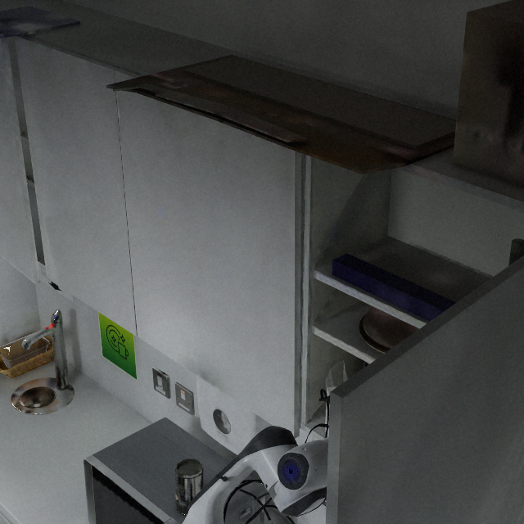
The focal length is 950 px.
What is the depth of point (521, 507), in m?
1.628
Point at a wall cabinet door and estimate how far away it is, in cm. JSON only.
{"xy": [82, 231], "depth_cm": 256.9}
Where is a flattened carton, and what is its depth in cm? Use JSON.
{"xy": [283, 116], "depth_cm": 185.4}
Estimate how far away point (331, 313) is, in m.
2.054
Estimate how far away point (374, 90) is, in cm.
202.0
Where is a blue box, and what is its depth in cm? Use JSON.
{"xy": [411, 291], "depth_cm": 180.3}
